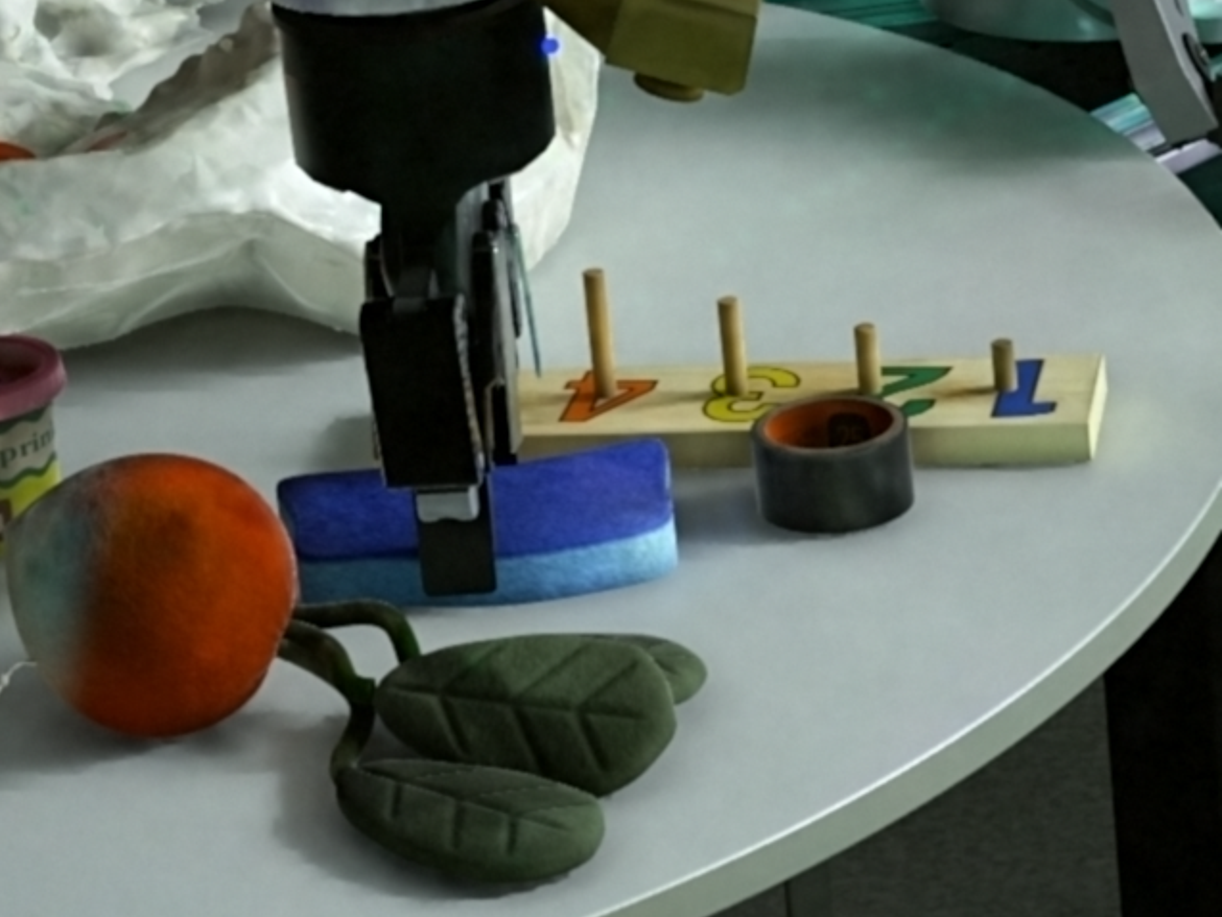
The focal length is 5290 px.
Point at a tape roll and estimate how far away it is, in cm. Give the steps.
Pixel: (869, 486)
Opposite edges: (754, 471), (910, 457)
Size in the image = √((910 − 754)² + (471 − 457)²) = 157 px
Actual size ≈ 4.6 cm
Distance from the camera = focal length × actual size / size in the image = 5290 × 4.6 / 157 = 155.0 cm
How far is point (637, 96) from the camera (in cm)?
191.6
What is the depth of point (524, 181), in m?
1.75
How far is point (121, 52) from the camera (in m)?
2.03
